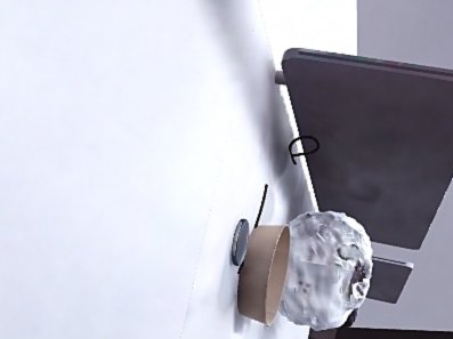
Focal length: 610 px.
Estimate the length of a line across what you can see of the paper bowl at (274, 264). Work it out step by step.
Real span ≈ 16.8 cm
Edge pixels: (252, 319), (275, 224)
Span in the image = sqrt((275 - 252)^2 + (319 - 224)^2) = 98 px
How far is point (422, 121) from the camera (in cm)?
104.8
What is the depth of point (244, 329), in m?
1.152
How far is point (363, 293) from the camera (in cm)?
136.3
